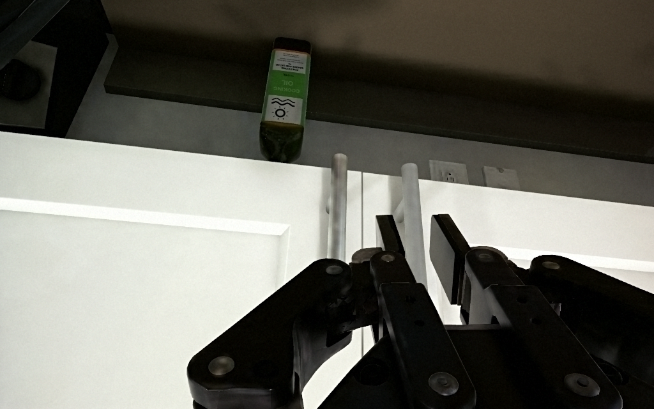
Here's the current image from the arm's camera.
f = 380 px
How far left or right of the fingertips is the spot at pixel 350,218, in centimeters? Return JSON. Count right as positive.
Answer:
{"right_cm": -2.1}
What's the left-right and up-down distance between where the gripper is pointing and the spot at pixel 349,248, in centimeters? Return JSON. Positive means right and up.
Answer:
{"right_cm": -2.2, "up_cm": -5.8}
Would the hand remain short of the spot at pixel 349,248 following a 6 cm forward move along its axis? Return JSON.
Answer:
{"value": true}
